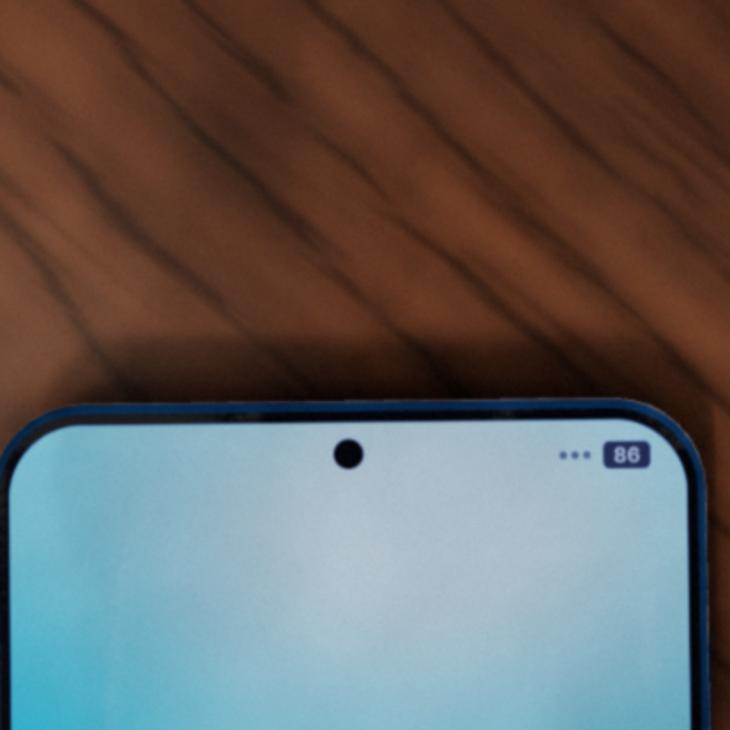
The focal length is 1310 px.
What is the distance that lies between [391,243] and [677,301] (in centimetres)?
3.3

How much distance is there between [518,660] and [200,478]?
0.126 ft

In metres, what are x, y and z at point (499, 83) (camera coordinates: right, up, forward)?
(0.015, 0.032, 0.149)

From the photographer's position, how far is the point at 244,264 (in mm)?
148

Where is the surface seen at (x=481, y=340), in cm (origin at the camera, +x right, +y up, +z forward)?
(1.3, 0.3, 14.8)

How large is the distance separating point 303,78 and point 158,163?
1.9 cm

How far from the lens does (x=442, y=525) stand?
0.450 feet

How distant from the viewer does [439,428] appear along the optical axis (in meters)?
0.14

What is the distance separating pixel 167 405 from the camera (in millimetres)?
138

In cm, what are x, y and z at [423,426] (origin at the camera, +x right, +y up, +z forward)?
(0.6, -0.7, 13.7)

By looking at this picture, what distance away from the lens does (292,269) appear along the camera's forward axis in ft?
0.48

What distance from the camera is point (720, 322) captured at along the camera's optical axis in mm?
148

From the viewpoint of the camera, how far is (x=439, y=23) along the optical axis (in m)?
0.15

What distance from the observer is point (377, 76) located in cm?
14.9

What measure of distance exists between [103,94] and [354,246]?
3.3 cm

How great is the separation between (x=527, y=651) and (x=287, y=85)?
0.223ft

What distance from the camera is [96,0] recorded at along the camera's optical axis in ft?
0.49
